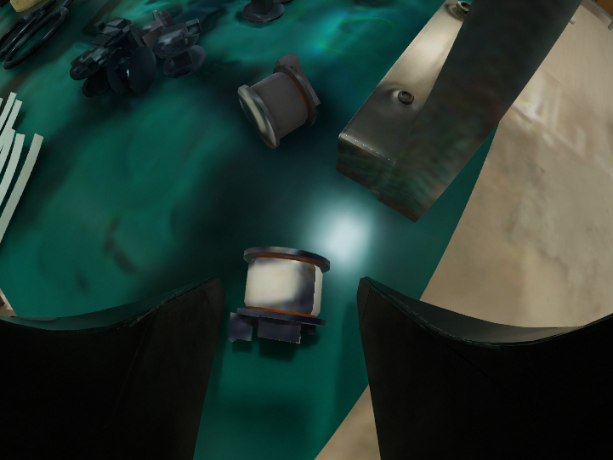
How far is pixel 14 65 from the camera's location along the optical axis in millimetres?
185

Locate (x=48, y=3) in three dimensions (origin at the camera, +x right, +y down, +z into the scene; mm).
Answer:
(-284, -246, 212)

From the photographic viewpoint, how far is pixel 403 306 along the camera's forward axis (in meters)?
0.067

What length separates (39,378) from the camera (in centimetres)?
2.9

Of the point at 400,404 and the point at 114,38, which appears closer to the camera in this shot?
the point at 400,404

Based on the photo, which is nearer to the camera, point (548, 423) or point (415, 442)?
point (548, 423)

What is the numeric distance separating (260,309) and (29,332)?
80mm

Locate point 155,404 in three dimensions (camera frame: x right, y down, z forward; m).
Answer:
(-0.034, 0.039, 0.060)

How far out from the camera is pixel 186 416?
7.6cm

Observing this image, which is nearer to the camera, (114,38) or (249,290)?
(249,290)

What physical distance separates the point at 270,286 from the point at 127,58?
0.160 m

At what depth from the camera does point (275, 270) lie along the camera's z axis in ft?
0.347

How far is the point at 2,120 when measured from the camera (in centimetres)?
16.2

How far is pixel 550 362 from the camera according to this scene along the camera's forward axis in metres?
0.022

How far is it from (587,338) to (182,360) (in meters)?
0.085

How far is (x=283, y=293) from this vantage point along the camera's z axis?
10.3cm

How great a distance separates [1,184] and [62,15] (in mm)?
181
